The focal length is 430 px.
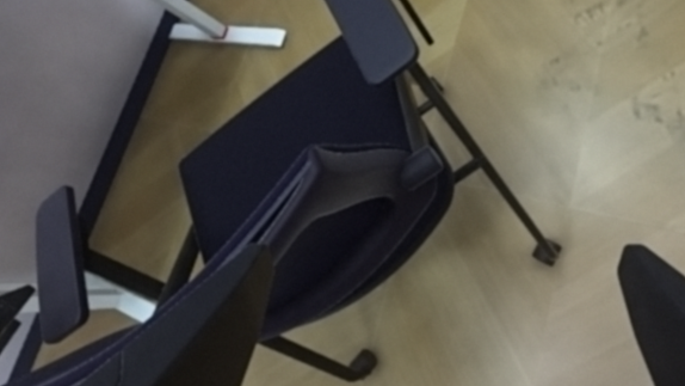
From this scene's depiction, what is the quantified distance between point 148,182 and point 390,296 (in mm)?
1059

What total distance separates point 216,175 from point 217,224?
0.090m

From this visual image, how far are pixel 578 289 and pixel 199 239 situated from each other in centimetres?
77.1

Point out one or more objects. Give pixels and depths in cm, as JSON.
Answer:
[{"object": "black chair", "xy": [340, 161], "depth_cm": 35.4}]

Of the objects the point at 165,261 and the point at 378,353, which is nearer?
the point at 378,353

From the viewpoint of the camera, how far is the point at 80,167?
5.816ft

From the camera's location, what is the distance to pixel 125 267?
0.772 m

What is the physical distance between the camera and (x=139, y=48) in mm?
1801

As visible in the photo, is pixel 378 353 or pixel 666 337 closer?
pixel 666 337

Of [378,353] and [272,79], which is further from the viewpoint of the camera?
[272,79]

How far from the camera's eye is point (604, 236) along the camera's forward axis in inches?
34.67

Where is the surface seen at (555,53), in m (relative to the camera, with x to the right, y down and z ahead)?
(0.553, -0.361, 1.002)

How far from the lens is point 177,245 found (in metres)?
1.603

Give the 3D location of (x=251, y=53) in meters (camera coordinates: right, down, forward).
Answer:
(-0.311, -0.513, 1.615)

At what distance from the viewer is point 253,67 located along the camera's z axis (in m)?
1.592

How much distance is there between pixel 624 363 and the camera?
829 millimetres

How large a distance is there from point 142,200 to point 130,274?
1.052 metres

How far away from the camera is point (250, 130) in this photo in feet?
2.716
